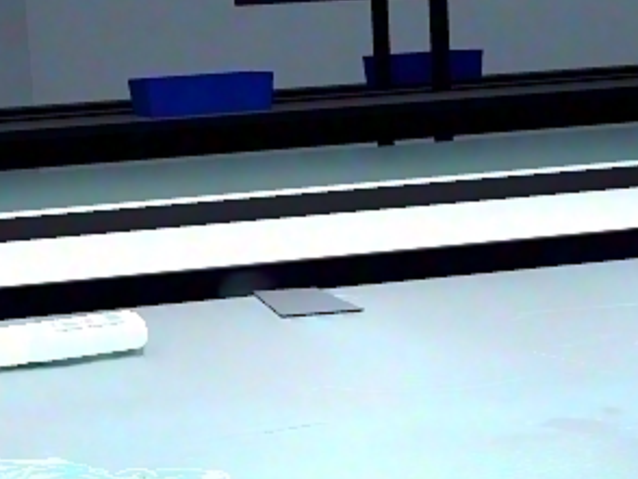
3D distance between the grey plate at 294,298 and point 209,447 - 412 millimeters
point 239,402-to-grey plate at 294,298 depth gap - 312 millimeters
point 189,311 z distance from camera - 1187 millimeters
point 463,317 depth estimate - 1102 millimeters
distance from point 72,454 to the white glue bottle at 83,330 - 236 millimeters
